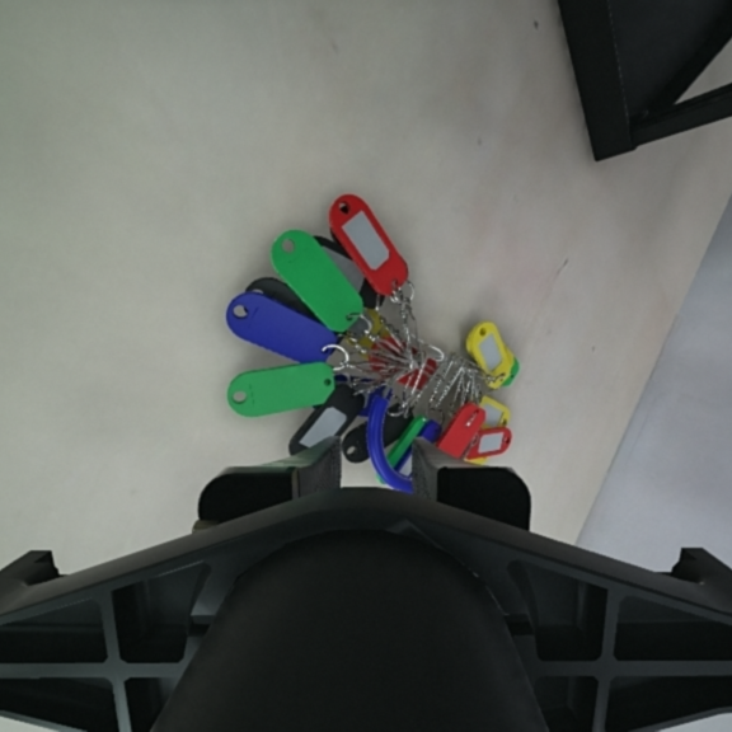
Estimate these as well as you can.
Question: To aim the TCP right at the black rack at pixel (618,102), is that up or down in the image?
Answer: up

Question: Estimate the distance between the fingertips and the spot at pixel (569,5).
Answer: 0.274 m

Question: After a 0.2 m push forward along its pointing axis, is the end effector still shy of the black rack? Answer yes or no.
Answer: no

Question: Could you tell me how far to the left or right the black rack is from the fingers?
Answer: 0.149 m to the right

